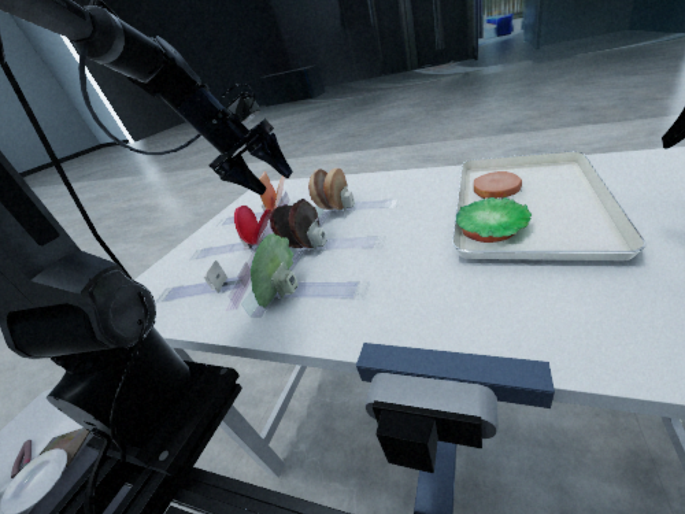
Q: Between the white tray at (561,178) and the clear shelf pusher rack at (347,291), which is nearer the lens?
[A] the clear shelf pusher rack [B] the white tray
A: [A]
Q: How far back from the lens is the surface at (526,437)?
[A] 143.7cm [B] 88.1cm [C] 382.5cm [D] 234.4cm
A: [B]
Q: How far into the scene is the surface at (673,306), counting from the camera?
[A] 30.7cm [B] 57.7cm
A: [A]
Q: Depth-wise, which is further back, the surface at (302,444) or the pinkish-brown disc at (500,180)?
[A] the surface at (302,444) [B] the pinkish-brown disc at (500,180)
A: [A]
